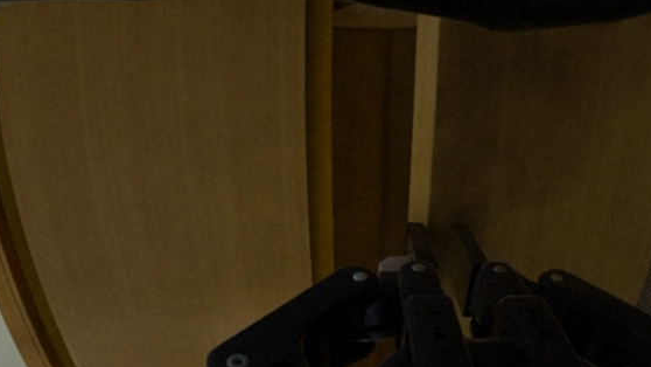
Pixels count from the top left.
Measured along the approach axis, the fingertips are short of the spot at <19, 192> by 3.8 cm.
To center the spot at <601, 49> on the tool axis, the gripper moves 8.5 cm to the right and 8.7 cm up.
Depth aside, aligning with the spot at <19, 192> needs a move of 25.5 cm to the left and 1.9 cm up.
